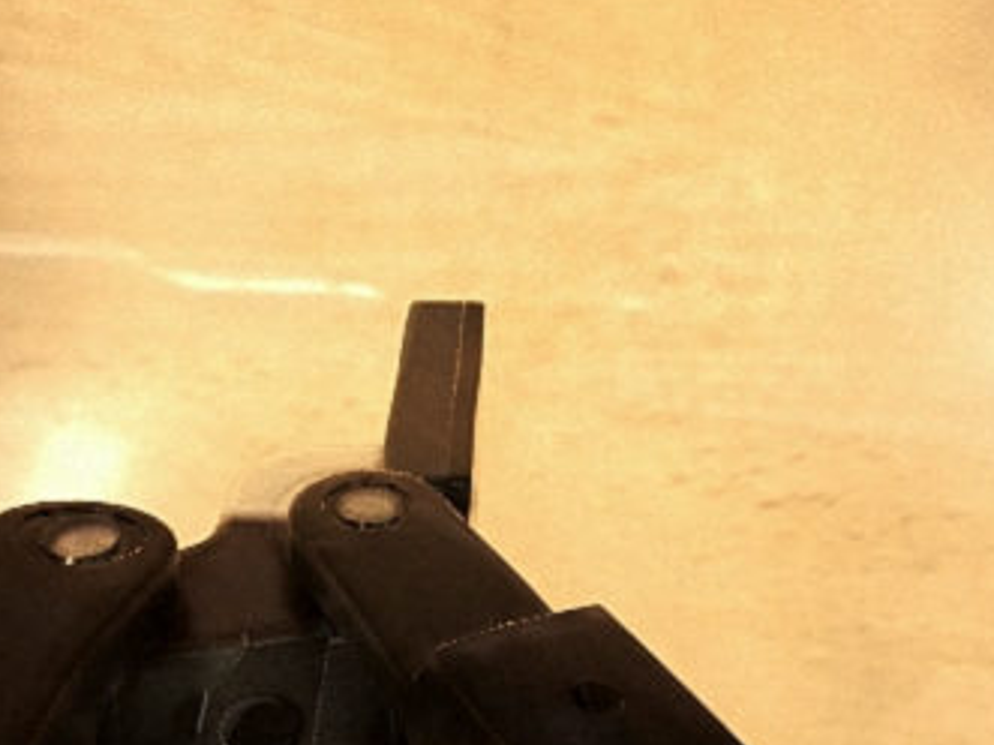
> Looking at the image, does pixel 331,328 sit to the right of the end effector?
Nope
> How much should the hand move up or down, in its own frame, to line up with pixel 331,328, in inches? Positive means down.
1.4
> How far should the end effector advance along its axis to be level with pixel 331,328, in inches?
3.6
